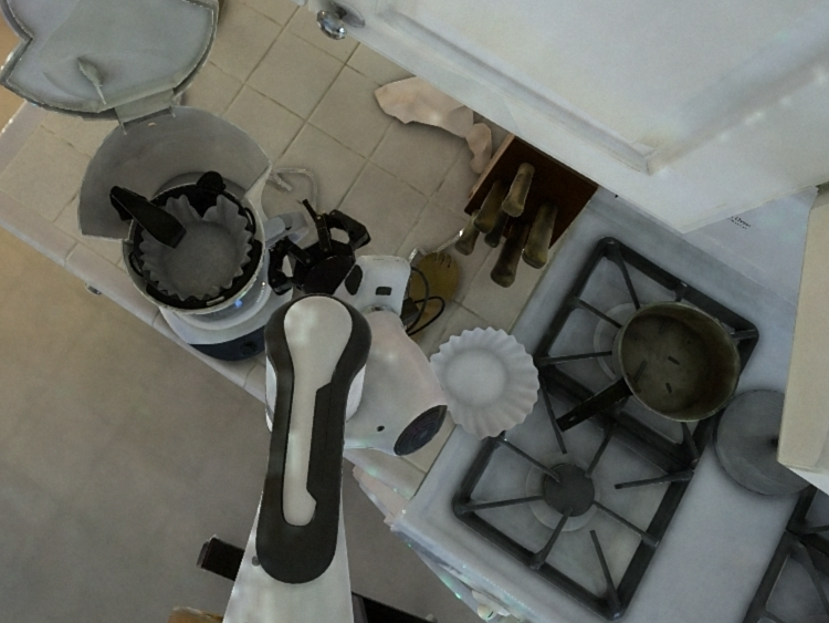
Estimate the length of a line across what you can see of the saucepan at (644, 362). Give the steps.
Actual size ≈ 13.3 cm
Endpoints: (640, 307), (648, 409)
Apparent size = sqrt((648 - 640)^2 + (409 - 307)^2) = 102 px
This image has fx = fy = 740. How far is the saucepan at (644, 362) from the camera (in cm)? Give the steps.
Distance from the camera = focal length * actual size / apparent size = 740 * 13.3 / 102 = 96.5 cm
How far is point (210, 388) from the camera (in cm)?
192.4
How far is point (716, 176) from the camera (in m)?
0.509
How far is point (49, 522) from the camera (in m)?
1.848
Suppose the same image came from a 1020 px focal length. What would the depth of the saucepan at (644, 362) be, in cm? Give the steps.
Distance from the camera = focal length * actual size / apparent size = 1020 * 13.3 / 102 = 133.0 cm
